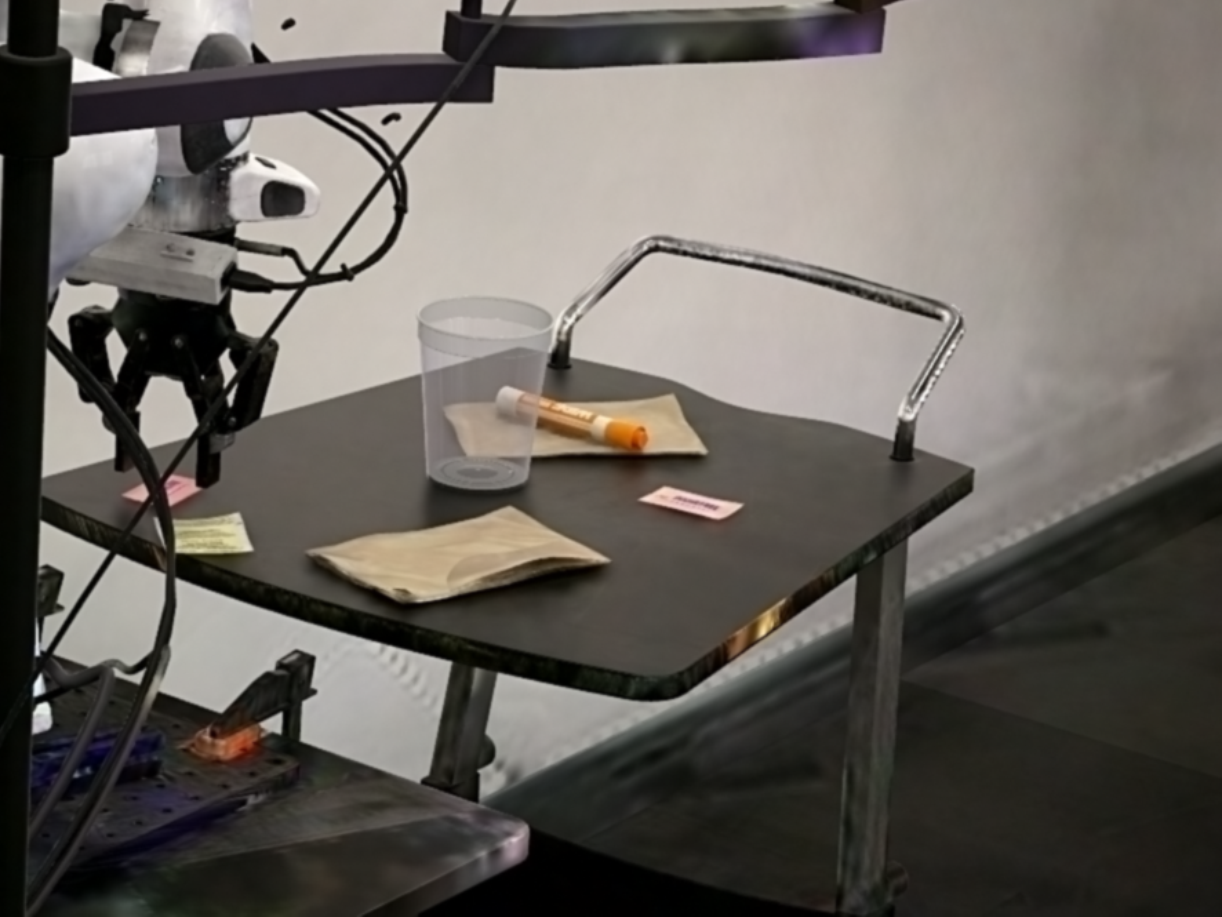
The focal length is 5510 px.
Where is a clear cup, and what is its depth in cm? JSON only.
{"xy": [484, 348], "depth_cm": 359.3}
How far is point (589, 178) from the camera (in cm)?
530.2
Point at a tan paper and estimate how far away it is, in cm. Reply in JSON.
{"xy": [538, 556], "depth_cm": 351.0}
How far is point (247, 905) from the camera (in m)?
3.05
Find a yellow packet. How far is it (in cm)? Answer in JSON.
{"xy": [226, 539], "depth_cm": 351.6}
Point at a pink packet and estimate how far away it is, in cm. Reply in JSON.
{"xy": [683, 498], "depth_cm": 364.1}
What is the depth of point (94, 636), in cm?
481.0
